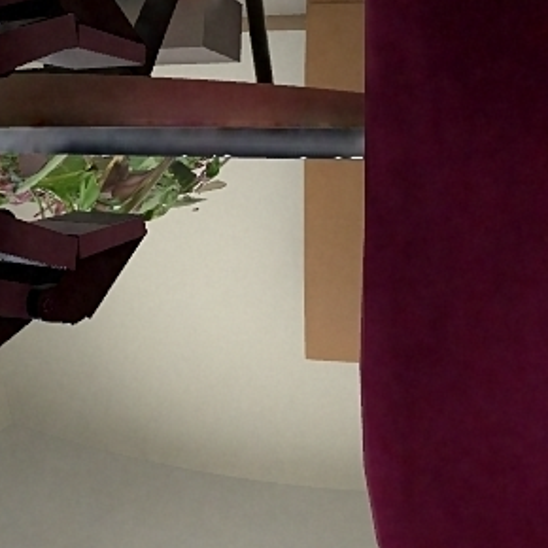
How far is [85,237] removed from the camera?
134 millimetres

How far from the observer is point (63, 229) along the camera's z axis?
0.14 metres

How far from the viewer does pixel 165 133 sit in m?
0.15

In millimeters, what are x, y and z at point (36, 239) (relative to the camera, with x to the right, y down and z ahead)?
(-54, -6, 115)

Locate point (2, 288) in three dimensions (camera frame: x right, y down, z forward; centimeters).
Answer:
(-6.0, 0.6, 11.1)

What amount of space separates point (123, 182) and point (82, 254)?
30.2cm

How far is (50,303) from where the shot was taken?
0.12 meters

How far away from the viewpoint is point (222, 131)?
0.14 meters

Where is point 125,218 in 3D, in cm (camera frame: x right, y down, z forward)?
(-4.5, -1.5, 15.8)

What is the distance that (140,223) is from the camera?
0.534 feet

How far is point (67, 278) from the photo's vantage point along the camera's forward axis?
12.8 centimetres

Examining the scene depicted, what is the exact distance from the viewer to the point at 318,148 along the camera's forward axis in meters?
0.14

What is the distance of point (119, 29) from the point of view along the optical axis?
137mm
